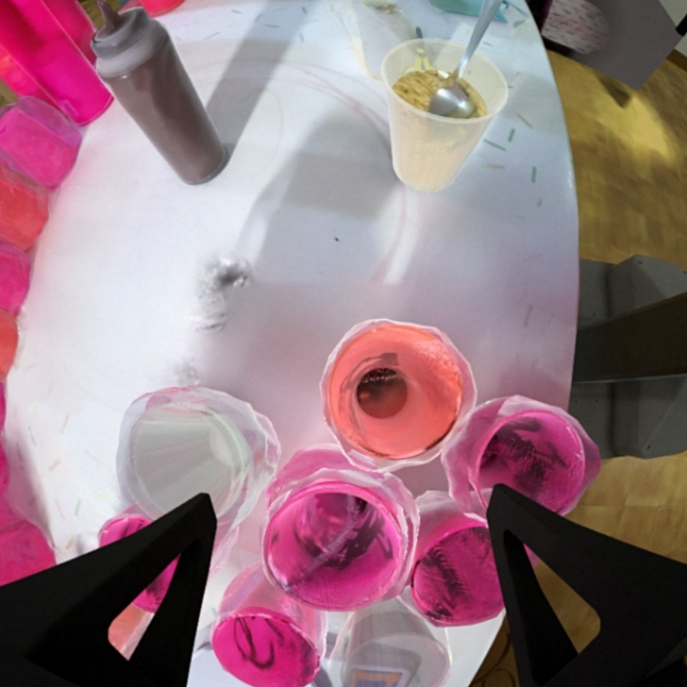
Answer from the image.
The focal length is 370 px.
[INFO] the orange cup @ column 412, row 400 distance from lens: 28.7 centimetres.
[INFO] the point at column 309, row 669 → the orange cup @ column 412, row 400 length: 22.0 centimetres.
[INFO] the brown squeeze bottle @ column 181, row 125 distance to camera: 26.5 centimetres.
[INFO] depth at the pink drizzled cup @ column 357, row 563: 21.1 centimetres.
